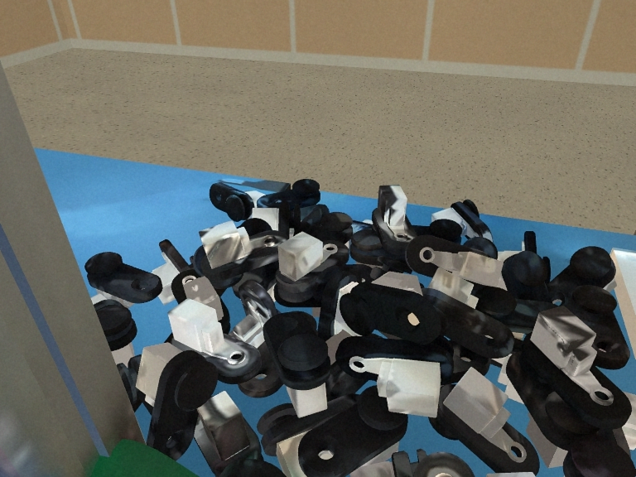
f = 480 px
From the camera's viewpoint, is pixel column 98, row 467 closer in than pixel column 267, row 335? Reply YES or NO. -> YES
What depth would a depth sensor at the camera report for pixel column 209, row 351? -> About 23.2 cm
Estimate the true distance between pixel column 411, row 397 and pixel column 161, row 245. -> About 20.9 cm
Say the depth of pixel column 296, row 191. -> About 37.4 cm
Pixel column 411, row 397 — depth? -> About 19.1 cm
